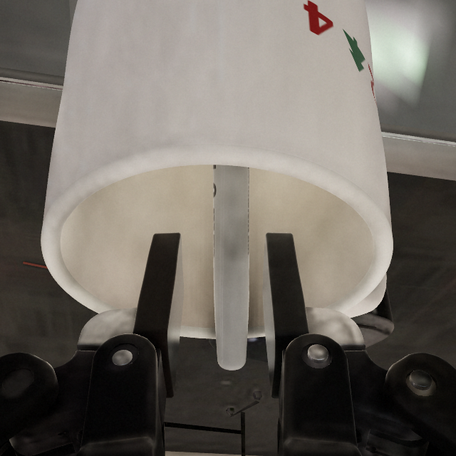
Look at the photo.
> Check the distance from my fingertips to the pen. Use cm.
around 1.5 cm
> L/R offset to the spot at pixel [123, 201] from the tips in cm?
3.4 cm to the left
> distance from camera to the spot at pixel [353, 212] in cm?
around 16.1 cm
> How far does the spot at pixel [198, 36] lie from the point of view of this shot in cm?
around 11.7 cm
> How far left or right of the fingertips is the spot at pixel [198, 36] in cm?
0.5 cm to the left
